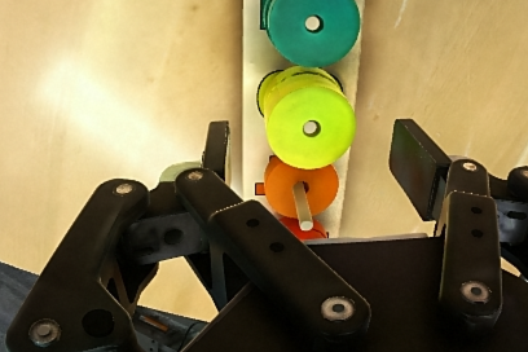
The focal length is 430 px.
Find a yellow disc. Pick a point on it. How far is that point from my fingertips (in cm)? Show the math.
Where the fingertips would meet: at (309, 136), depth ~ 16.4 cm
Yellow disc: at (330, 118), depth ~ 17.1 cm
Forward = object depth - fingertip depth = 17.1 - 16.4 = 0.7 cm
Right of the fingertips ~ 0.9 cm
Down from the fingertips ~ -0.8 cm
Distance = sqrt(forward**2 + right**2 + down**2) = sqrt(0.7**2 + 0.9**2 + (-0.8)**2) = 1.4 cm
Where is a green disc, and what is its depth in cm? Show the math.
Position in the image: (303, 40)
Edges: (267, 22), (359, 22)
Apparent size = 359 - 267 = 92 px
Physical size ~ 3.7 cm
Depth = focal length * physical size / apparent size = 430 * 3.7 / 92 = 17.3 cm
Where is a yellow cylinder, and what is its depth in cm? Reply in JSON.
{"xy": [302, 70], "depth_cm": 18.4}
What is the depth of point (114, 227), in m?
0.09
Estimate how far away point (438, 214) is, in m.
0.13
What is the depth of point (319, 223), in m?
0.23
